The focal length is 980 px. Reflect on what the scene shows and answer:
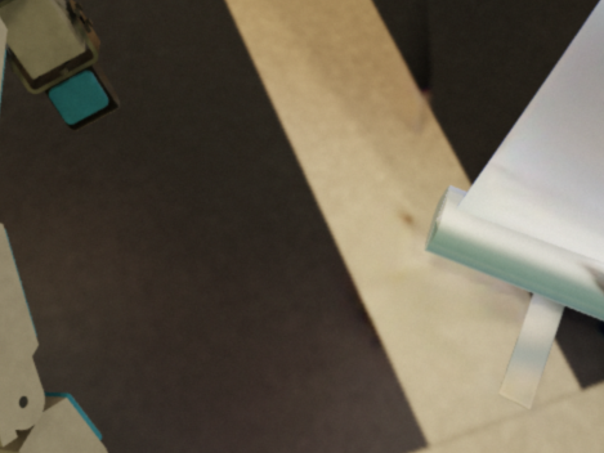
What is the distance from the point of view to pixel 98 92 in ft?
1.371

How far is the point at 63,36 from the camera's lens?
0.406m

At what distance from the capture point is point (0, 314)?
24.1cm

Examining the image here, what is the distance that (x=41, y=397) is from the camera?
251 millimetres

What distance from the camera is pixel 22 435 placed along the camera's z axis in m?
0.249

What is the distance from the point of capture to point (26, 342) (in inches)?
9.75

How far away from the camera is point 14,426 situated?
0.798ft
